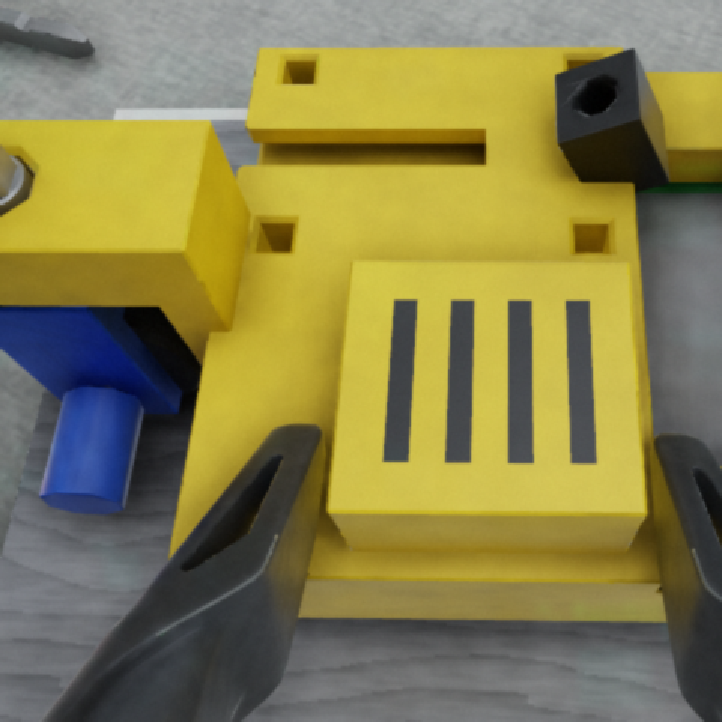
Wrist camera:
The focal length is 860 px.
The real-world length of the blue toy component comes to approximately 1.8 centimeters.
